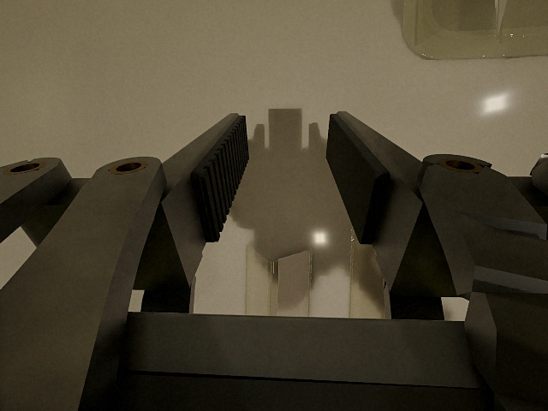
* **distance from camera to point (134, 91) (centimeters):** 22.8
* **more distant of point (336, 322) / point (331, 236):** point (331, 236)
* **measured depth of point (165, 103) (centimeters):** 22.4
* **point (116, 117) camera depth (centimeters):** 23.2
* **d(point (116, 117), point (331, 236)) (centimeters):** 24.0
* **point (35, 140) camera distance (centimeters):** 24.5
* **depth of point (26, 109) (centimeters):** 24.4
